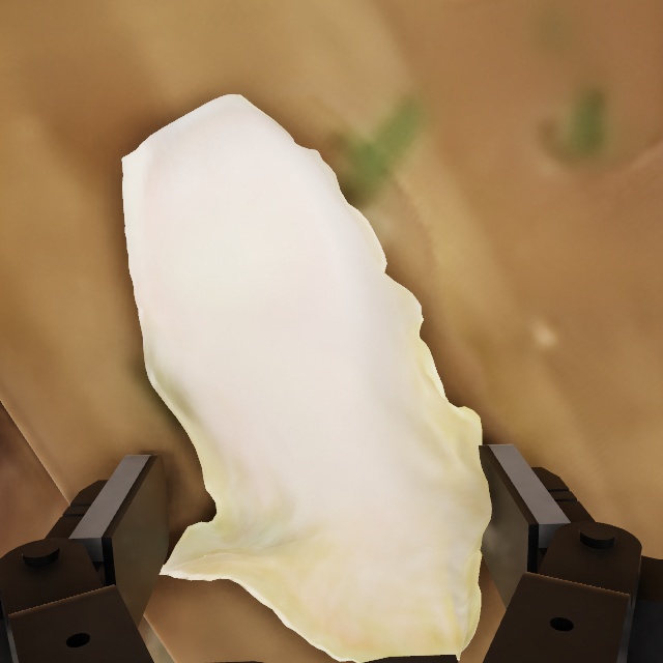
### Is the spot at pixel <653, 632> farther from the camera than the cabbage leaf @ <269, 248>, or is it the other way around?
The cabbage leaf @ <269, 248>

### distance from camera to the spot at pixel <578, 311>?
149 mm

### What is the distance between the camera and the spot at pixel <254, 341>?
127 mm

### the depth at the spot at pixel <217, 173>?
127 mm

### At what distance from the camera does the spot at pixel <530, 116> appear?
140 mm

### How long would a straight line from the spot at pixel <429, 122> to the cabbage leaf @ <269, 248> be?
43 mm

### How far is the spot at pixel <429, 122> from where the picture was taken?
140 mm

